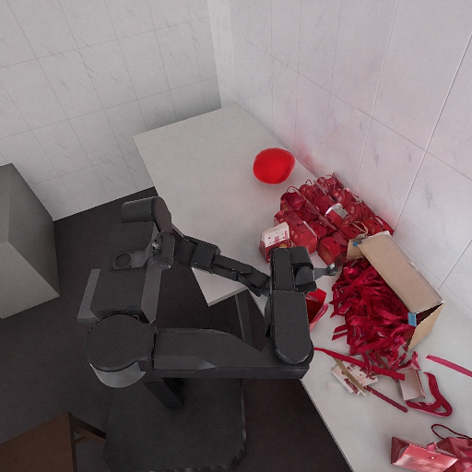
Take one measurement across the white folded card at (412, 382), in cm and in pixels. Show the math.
True size ≈ 6.2 cm
Endpoints: (400, 386), (420, 380)
Size in pixels = √((420 - 400)² + (386 - 380)²) = 21 px
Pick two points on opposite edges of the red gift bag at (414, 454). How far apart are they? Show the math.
True size ≈ 16.7 cm
Endpoints: (390, 452), (458, 460)
Size in pixels = √((458 - 390)² + (460 - 452)²) = 68 px
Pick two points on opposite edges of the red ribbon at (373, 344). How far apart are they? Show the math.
True size ≈ 14.0 cm
Endpoints: (351, 355), (390, 336)
Size in pixels = √((390 - 351)² + (355 - 336)²) = 43 px
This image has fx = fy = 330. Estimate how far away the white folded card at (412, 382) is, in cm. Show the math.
Depth = focal length × true size / size in pixels = 330 × 6.2 / 21 = 97.4 cm
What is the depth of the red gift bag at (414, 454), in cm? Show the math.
Depth = focal length × true size / size in pixels = 330 × 16.7 / 68 = 81.0 cm
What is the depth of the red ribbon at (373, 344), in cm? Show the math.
Depth = focal length × true size / size in pixels = 330 × 14.0 / 43 = 107.4 cm
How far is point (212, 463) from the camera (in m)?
1.331
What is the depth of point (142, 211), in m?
0.904
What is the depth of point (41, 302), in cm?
222.8
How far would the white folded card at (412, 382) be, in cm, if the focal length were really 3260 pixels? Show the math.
Depth = focal length × true size / size in pixels = 3260 × 6.2 / 21 = 962.5 cm
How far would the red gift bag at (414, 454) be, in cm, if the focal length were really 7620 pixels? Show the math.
Depth = focal length × true size / size in pixels = 7620 × 16.7 / 68 = 1871.4 cm
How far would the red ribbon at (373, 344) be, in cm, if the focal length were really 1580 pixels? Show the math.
Depth = focal length × true size / size in pixels = 1580 × 14.0 / 43 = 514.4 cm
